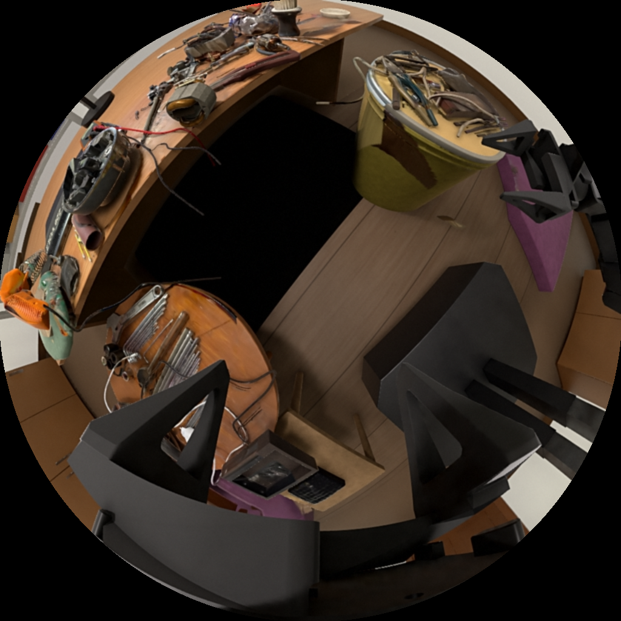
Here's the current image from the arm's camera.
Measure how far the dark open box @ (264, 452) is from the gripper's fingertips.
33.0 cm.

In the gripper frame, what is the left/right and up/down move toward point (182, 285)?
26.6 cm to the left, 5.6 cm down.

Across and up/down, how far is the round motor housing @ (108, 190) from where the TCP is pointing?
28.6 cm to the left, 14.6 cm up.

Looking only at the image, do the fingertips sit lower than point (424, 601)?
No.

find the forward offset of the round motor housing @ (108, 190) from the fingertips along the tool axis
14.3 cm.

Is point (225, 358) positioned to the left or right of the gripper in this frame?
Left.

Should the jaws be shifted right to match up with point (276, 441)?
No.

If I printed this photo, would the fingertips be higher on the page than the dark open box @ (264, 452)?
Yes.

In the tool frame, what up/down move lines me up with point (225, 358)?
19.0 cm down.

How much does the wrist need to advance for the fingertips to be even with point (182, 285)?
27.2 cm.

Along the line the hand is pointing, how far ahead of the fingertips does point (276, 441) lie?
10.7 cm.

